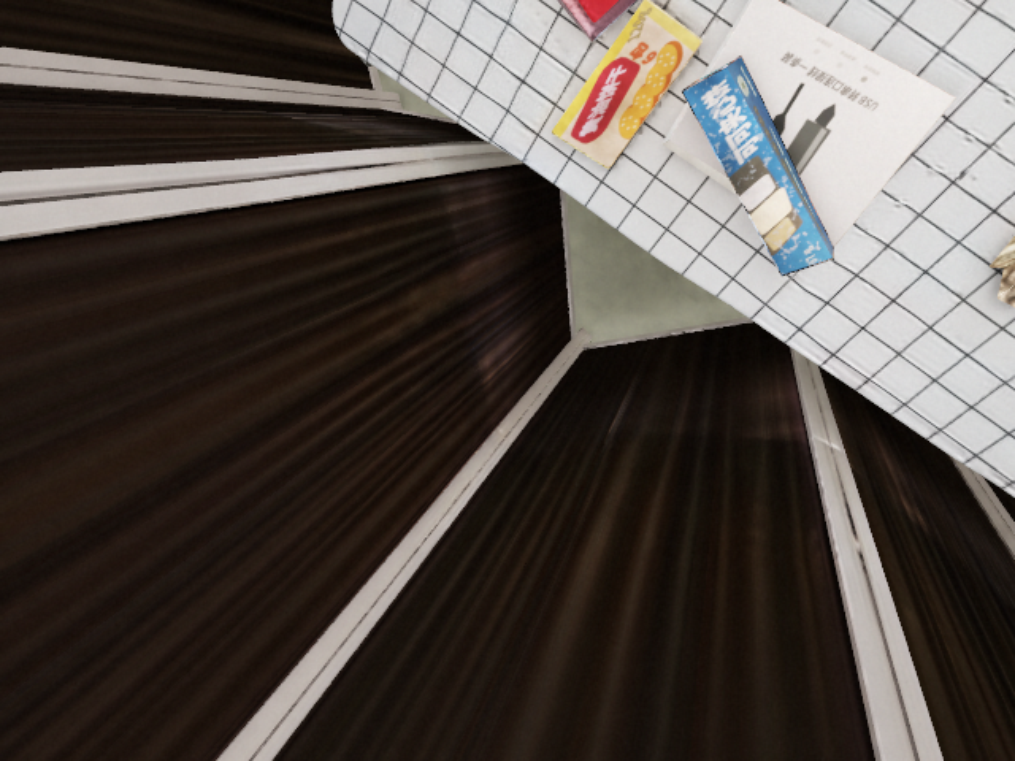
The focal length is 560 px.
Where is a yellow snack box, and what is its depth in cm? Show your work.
Position in the image: (633, 54)
Edge pixels: (597, 64), (654, 106)
Apparent span = √((654 - 597)² + (106 - 64)²) = 71 px
Actual span ≈ 7.7 cm
Depth = focal length × actual span / apparent span = 560 × 7.7 / 71 = 60.7 cm
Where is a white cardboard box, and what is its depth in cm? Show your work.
Position in the image: (804, 78)
Edge pixels: (726, 34), (895, 172)
Apparent span = √((895 - 726)² + (172 - 34)²) = 218 px
Actual span ≈ 20.6 cm
Depth = focal length × actual span / apparent span = 560 × 20.6 / 218 = 52.9 cm
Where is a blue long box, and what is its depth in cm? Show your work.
Position in the image: (733, 133)
Edge pixels: (711, 73), (808, 267)
Apparent span = √((808 - 711)² + (267 - 73)²) = 217 px
Actual span ≈ 20.4 cm
Depth = focal length × actual span / apparent span = 560 × 20.4 / 217 = 52.6 cm
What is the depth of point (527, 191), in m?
1.117
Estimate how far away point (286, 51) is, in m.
1.128
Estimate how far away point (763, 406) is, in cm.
86.7
